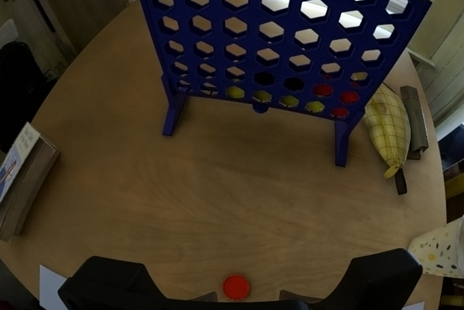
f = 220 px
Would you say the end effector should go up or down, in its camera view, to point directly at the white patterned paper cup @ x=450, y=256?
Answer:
Down.
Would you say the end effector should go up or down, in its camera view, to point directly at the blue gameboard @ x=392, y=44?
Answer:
Up.
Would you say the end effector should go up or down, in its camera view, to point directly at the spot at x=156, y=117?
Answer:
Up.
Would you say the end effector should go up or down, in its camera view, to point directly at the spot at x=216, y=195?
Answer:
Up.
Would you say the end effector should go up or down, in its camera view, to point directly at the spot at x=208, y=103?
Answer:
Up.
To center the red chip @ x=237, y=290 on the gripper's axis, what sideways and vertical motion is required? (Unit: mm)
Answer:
Shift 11 millimetres left and 75 millimetres down.
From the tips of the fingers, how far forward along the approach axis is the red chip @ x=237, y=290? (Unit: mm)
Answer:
About 70 millimetres, forward only.
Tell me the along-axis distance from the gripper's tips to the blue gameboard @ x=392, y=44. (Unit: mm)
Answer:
63 millimetres in the pointing direction.
